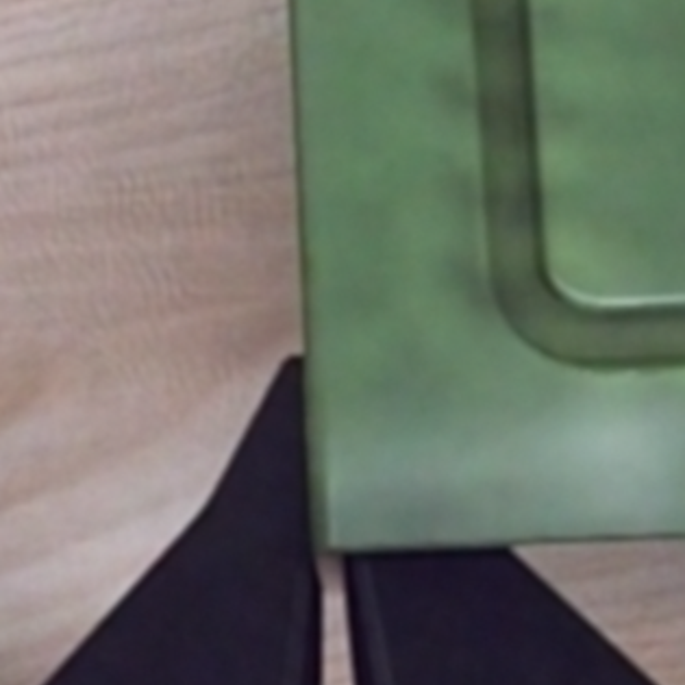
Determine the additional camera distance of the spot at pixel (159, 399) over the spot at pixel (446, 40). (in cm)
The distance from the camera to the spot at pixel (159, 399) exceeds that to the spot at pixel (446, 40) by 13.5 centimetres.
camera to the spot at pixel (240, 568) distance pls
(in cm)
In this image, the depth of the spot at pixel (240, 568) is roughly 7.1 centimetres.
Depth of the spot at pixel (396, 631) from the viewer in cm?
The depth of the spot at pixel (396, 631) is 6.4 centimetres.
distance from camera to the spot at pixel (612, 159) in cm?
Looking through the camera, the spot at pixel (612, 159) is about 6.3 centimetres away.
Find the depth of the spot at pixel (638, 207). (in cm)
From the viewpoint of this photo, the spot at pixel (638, 207) is 6.4 centimetres away.
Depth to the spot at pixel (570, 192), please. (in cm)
The camera's distance to the spot at pixel (570, 192) comes out to 6.4 centimetres.
